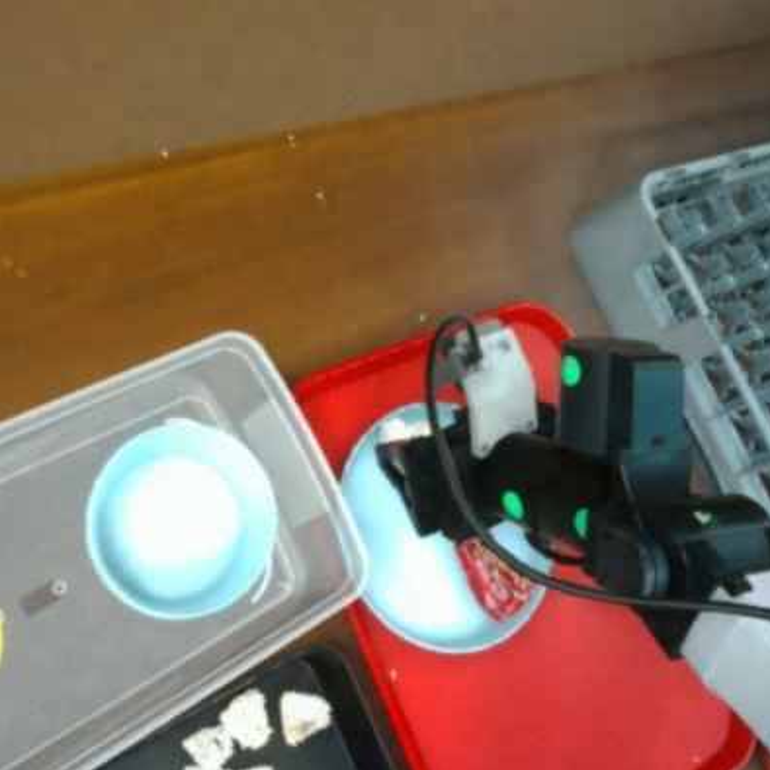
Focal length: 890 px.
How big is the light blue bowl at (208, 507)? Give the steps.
True size ≈ 11.9 cm
Opposite edges: (182, 424), (182, 617)
Apparent size = 617 − 424 = 193 px
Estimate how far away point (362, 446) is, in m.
0.68
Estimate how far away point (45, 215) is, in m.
0.67
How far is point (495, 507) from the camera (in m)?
0.57
